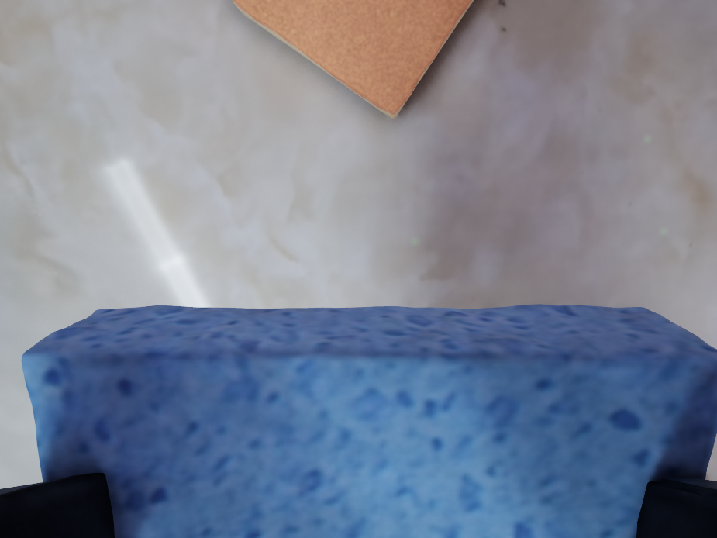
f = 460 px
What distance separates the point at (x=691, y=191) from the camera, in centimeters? ~17.7 cm
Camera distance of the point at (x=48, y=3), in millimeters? ~169 mm
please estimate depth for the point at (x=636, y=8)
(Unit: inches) ~6.5 in
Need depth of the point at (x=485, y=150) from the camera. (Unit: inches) ~6.9 in
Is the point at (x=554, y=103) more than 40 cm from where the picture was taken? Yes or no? no
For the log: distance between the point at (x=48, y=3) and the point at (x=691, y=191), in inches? ~9.9 in
